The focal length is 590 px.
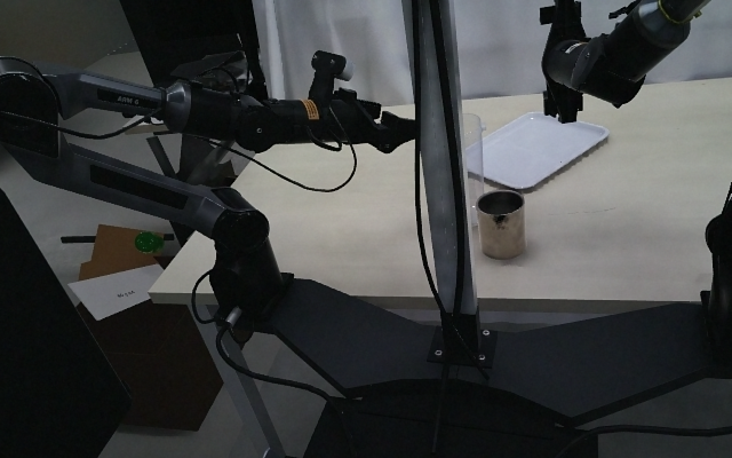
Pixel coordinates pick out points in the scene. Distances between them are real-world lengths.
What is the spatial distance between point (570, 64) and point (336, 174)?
0.593 meters

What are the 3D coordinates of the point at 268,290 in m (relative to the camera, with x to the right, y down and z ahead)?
(-0.134, 0.084, 0.808)

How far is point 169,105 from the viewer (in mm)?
659

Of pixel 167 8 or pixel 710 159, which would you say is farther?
pixel 167 8

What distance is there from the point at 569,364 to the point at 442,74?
1.188 ft

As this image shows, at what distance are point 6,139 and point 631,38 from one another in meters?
0.609

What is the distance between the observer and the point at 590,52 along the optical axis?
635 mm

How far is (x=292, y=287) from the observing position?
2.806 ft

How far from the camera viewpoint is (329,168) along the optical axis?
1228mm

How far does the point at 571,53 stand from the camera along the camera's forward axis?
0.708 m

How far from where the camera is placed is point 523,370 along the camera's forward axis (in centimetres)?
66.0

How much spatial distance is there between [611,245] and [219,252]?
55.5 cm

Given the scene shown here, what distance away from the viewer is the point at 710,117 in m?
1.104

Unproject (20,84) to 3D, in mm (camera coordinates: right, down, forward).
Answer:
(-320, -134, 547)

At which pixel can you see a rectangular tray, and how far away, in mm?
[530,152], 1119 mm

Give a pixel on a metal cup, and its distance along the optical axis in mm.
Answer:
[507, 206], 899 mm

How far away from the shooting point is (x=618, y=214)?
35.98 inches

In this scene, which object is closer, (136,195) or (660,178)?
(136,195)
